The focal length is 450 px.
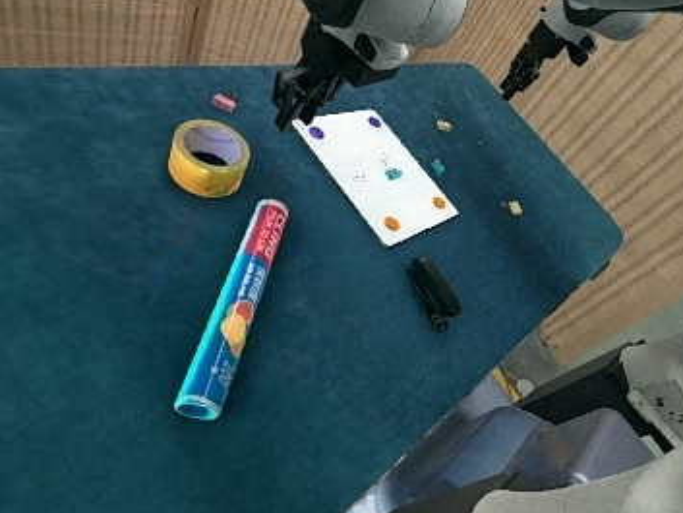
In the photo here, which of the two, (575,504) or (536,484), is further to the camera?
(536,484)

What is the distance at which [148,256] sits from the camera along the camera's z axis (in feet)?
1.920

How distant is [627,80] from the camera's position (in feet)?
4.534

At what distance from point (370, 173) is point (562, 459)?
1.903ft

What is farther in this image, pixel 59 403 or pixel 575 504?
pixel 59 403

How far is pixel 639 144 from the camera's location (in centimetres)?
140.7

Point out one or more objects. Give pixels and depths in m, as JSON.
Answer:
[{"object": "whiteboard", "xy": [378, 192], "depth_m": 0.815}, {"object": "black stapler", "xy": [430, 295], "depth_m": 0.702}, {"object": "yellow tape roll", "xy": [206, 181], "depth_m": 0.641}]

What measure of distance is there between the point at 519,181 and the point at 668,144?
2.329 feet

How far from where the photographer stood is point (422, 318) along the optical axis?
0.700 metres

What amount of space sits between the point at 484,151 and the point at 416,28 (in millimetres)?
704

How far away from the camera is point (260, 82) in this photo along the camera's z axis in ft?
2.828

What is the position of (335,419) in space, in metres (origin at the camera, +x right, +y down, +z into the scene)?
(-0.002, 0.197, 0.559)

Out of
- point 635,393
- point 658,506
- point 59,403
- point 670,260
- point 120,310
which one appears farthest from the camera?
point 670,260

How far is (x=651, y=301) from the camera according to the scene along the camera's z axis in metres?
1.491

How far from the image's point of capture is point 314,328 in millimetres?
618

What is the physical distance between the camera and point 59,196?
1.921ft

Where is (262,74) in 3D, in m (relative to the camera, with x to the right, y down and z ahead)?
(-0.143, -0.348, 0.877)

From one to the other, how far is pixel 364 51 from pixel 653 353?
0.738 metres
